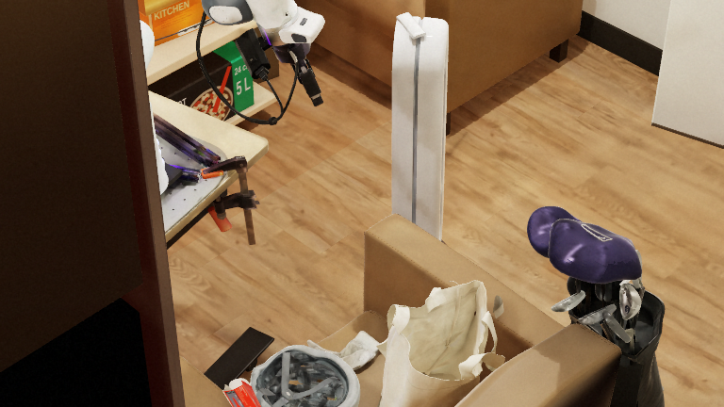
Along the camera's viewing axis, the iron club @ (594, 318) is 9.9 ft out.
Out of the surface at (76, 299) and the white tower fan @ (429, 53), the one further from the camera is the white tower fan @ (429, 53).
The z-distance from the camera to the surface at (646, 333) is 10.5 ft.
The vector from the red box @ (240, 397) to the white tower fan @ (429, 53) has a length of 3.1 ft.
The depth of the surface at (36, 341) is 5.6 ft.
